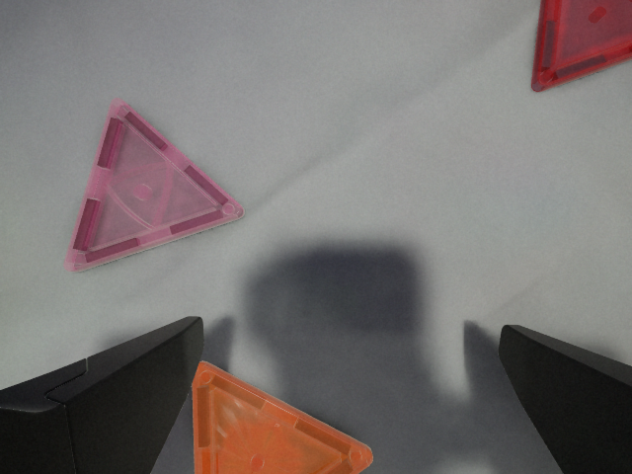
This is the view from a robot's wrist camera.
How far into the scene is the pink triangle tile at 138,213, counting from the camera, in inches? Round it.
around 6 inches
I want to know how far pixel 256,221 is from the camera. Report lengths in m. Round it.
around 0.15 meters
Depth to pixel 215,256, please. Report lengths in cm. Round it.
around 15 centimeters
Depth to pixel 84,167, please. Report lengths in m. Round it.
around 0.15 meters
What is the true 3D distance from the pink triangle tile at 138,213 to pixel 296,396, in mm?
around 92 millimeters
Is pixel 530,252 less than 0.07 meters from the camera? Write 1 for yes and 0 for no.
0
